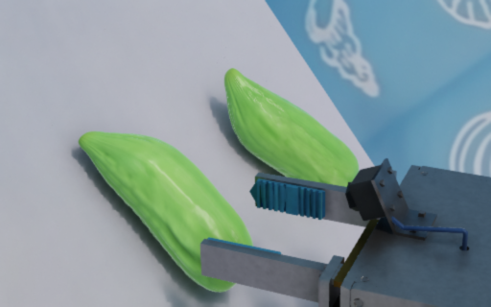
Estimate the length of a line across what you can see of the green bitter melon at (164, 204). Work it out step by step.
Real span: about 4.9 cm
Endpoints: (143, 223), (202, 172)
Span in pixels = sqrt((202 - 143)^2 + (223 - 172)^2) = 78 px
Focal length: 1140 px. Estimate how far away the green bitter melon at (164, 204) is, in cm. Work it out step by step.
Depth = focal length * real span / span in pixels = 1140 * 4.9 / 78 = 71.6 cm
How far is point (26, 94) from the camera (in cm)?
72.1
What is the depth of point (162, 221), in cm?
69.9
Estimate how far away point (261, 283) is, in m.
0.656
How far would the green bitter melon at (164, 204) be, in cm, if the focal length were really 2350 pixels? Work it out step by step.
Depth = focal length * real span / span in pixels = 2350 * 4.9 / 78 = 147.6 cm
